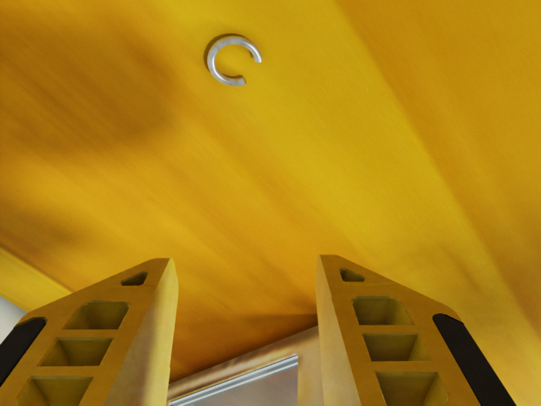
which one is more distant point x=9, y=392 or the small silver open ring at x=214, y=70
The small silver open ring at x=214, y=70.
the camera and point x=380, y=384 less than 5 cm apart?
Nope.
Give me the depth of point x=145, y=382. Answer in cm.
10.9 cm.
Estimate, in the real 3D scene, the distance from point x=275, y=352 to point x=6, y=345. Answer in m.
0.222 m.
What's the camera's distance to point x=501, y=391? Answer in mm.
87 mm.
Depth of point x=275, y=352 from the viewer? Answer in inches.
12.0 in.
